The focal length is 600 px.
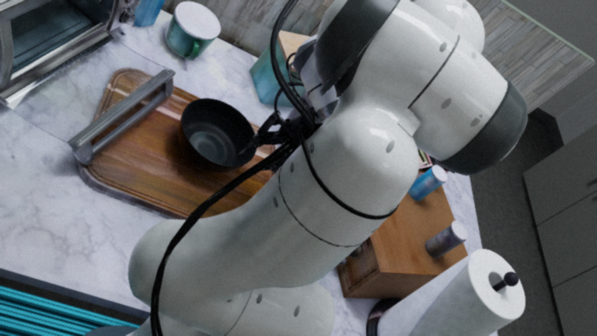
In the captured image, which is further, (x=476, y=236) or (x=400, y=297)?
(x=476, y=236)

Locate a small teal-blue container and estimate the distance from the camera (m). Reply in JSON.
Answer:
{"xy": [428, 183], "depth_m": 1.324}

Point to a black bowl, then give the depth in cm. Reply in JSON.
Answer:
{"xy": [207, 120], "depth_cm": 127.9}

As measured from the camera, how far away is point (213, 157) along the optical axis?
1.248 metres

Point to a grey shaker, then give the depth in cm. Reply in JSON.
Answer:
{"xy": [448, 239], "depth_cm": 124.6}

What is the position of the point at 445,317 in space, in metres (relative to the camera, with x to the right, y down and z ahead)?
(0.269, 0.273, 1.092)

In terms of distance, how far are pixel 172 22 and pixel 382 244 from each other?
0.675 m

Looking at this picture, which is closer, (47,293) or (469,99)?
(469,99)

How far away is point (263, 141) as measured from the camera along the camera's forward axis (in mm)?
1163

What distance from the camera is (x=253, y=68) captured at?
148.6 centimetres

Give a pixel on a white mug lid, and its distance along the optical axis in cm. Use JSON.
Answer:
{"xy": [195, 20], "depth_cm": 136.0}

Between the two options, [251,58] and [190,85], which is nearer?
[190,85]

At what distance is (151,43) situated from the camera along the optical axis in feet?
4.483

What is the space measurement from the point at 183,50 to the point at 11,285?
3.047 feet

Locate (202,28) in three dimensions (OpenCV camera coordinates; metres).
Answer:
(-0.218, -0.316, 1.358)

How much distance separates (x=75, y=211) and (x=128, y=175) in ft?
0.401

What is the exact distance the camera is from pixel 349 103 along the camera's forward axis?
54.0 cm

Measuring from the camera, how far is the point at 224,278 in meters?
0.611

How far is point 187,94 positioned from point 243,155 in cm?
19.4

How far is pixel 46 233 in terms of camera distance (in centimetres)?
98.9

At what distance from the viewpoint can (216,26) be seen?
1.389 m
